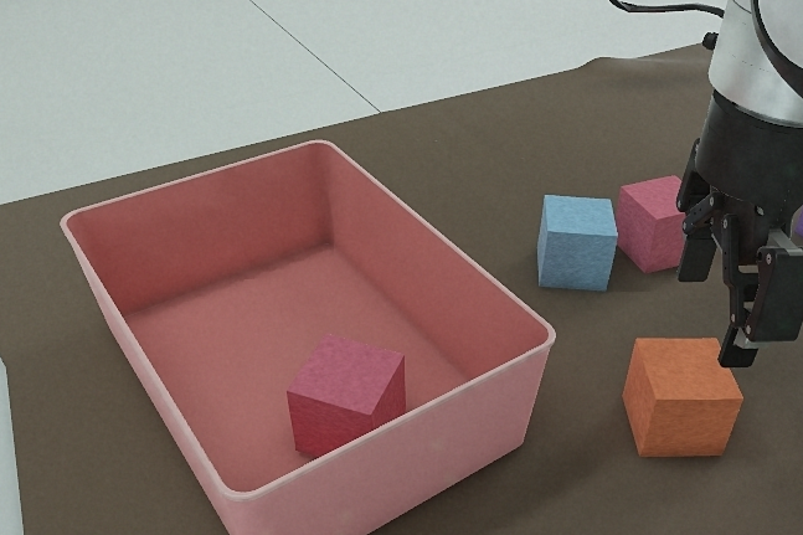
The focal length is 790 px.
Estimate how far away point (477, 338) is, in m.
0.598
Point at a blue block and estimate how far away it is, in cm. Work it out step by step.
Pixel: (580, 235)
Endpoints: (574, 288), (580, 197)
Span in pixels = sqrt((580 - 574)^2 + (288 - 197)^2) = 91 px
True span ≈ 8.5 cm
Depth = focal length * true span / span in pixels = 790 * 8.5 / 91 = 73.8 cm
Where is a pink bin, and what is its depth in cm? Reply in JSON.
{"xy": [284, 220], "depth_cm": 72.5}
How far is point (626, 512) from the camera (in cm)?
54.1
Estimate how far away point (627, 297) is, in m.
0.719
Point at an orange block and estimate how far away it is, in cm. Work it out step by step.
Pixel: (659, 409)
Endpoints: (681, 339), (683, 456)
Span in pixels = sqrt((683 - 681)^2 + (456 - 339)^2) = 117 px
True span ≈ 8.6 cm
Depth = focal length * true span / span in pixels = 790 * 8.6 / 117 = 58.1 cm
